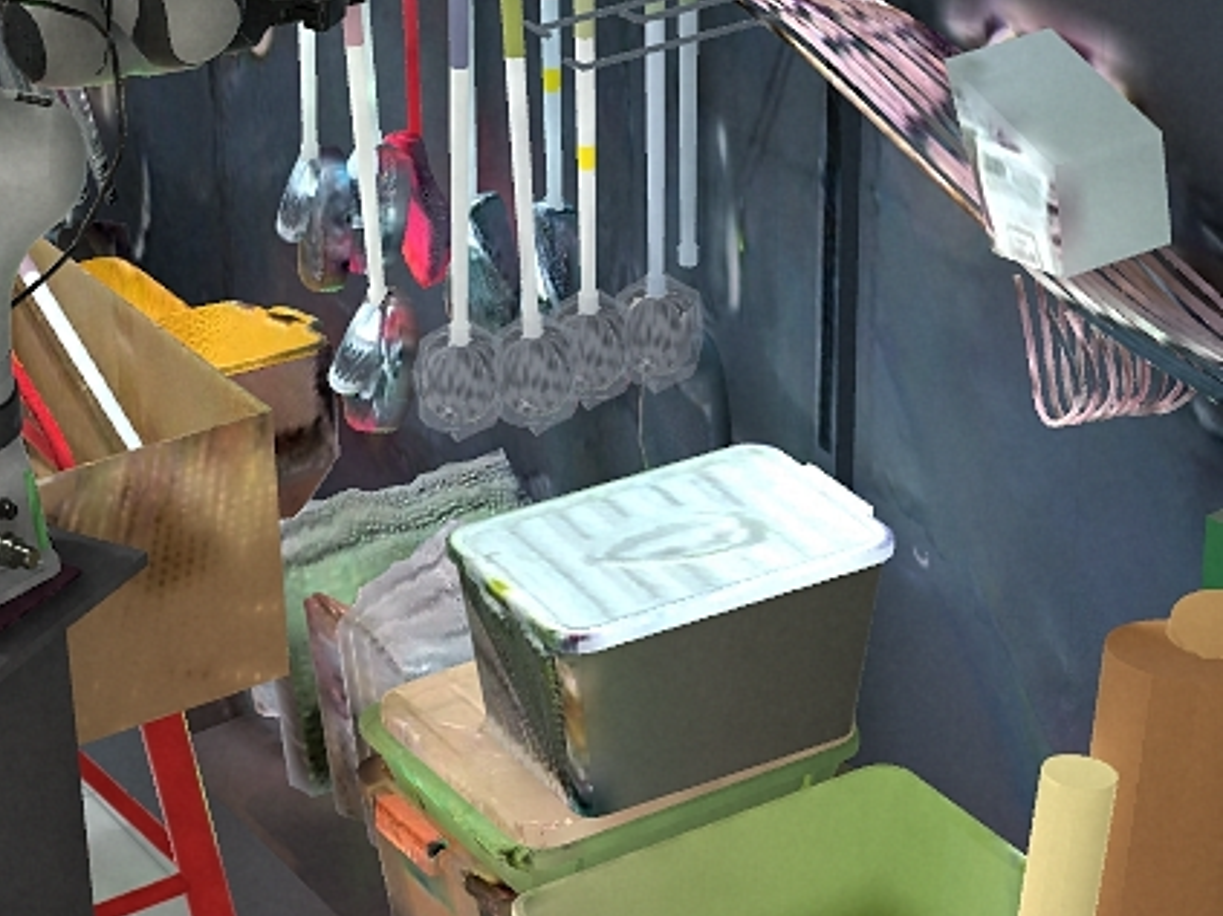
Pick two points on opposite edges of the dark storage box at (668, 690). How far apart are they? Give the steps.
Physical size ≈ 32.6 cm
Edge pixels: (483, 694), (858, 686)
Size in pixels = √((858 − 483)² + (694 − 686)²) = 375 px
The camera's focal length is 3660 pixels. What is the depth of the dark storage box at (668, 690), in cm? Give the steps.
Distance = focal length × physical size / size in pixels = 3660 × 32.6 / 375 = 318.2 cm
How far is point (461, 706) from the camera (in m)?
3.295
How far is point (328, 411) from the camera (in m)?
3.804
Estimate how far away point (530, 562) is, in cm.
312.5
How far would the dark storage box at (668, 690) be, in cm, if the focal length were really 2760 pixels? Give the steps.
Distance = focal length × physical size / size in pixels = 2760 × 32.6 / 375 = 239.9 cm
